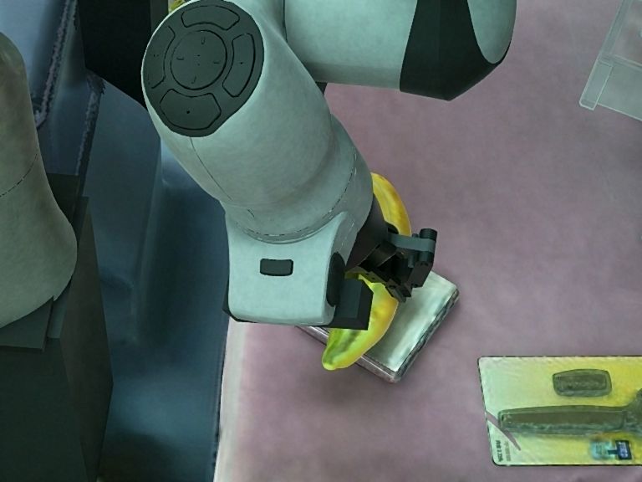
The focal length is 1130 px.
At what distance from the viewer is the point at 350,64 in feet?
2.053

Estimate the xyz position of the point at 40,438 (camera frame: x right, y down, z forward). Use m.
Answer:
(-0.260, 0.182, 1.048)

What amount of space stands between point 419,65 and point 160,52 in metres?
0.137

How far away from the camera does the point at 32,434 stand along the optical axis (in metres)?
1.043

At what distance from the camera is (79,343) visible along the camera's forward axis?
99.6cm

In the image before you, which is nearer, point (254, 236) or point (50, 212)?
point (254, 236)

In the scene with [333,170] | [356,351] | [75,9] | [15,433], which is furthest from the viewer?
[75,9]

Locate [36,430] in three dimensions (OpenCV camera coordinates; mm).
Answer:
(-260, 173, 1035)

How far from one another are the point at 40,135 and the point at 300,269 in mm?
439

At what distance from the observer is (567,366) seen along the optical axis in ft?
3.000

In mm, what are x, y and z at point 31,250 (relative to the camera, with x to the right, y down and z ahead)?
(-220, 7, 858)

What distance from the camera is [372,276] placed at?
2.625 ft

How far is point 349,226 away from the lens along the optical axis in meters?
0.685

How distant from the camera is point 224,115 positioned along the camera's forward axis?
56.7 centimetres

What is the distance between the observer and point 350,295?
69.4 cm

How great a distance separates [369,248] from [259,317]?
99mm

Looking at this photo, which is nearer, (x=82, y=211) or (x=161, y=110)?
(x=161, y=110)

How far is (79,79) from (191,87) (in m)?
0.632

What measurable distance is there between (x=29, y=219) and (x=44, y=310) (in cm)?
9.2

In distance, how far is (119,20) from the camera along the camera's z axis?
1297mm

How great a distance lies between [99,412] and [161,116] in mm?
650

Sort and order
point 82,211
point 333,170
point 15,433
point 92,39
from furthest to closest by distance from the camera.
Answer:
point 92,39 > point 15,433 > point 82,211 > point 333,170
